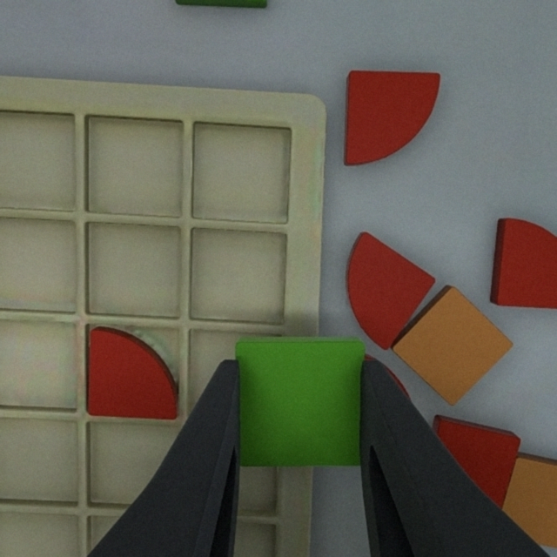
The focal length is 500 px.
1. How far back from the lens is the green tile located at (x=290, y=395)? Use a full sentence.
The green tile located at (x=290, y=395) has a depth from the camera of 9.6 centimeters.
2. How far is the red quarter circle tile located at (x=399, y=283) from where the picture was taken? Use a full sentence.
Seen from the camera, the red quarter circle tile located at (x=399, y=283) lies at a depth of 13.9 centimeters.
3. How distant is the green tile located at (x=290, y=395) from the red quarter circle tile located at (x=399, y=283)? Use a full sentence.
The vector from the red quarter circle tile located at (x=399, y=283) to the green tile located at (x=290, y=395) has a length of 5.7 centimeters.
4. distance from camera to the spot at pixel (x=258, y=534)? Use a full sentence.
From where the picture was taken, the spot at pixel (x=258, y=534) is about 14.8 centimeters away.
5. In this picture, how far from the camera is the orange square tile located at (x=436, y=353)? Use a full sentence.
Looking through the camera, the orange square tile located at (x=436, y=353) is about 14.1 centimeters away.
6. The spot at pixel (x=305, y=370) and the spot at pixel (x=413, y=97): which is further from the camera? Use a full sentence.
In this photo, of the spot at pixel (x=305, y=370) and the spot at pixel (x=413, y=97), the more distant one is the spot at pixel (x=413, y=97).
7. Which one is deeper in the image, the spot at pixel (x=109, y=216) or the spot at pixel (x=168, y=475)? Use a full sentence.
Checking the spot at pixel (x=168, y=475) against the spot at pixel (x=109, y=216), the farther from the camera turns out to be the spot at pixel (x=109, y=216).
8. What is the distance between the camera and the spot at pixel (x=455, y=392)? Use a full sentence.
The distance from the camera to the spot at pixel (x=455, y=392) comes out to 14.2 centimeters.
